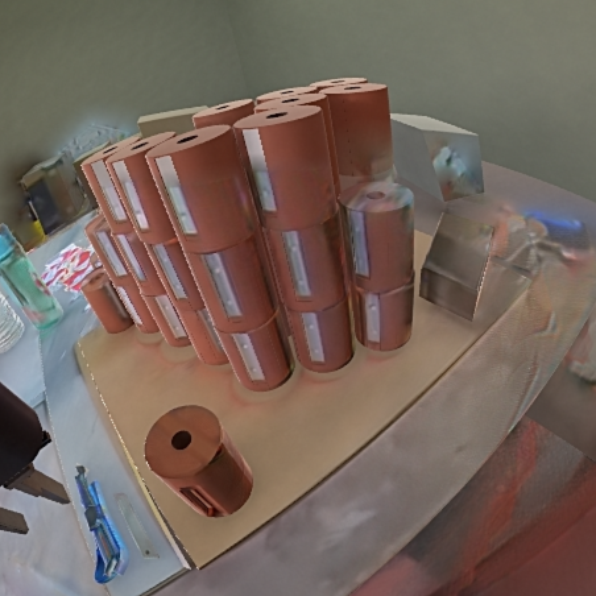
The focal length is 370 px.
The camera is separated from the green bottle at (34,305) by 62.6cm.
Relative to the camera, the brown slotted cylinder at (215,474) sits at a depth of 28.8cm.
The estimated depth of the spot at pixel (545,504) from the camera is 46.0cm.
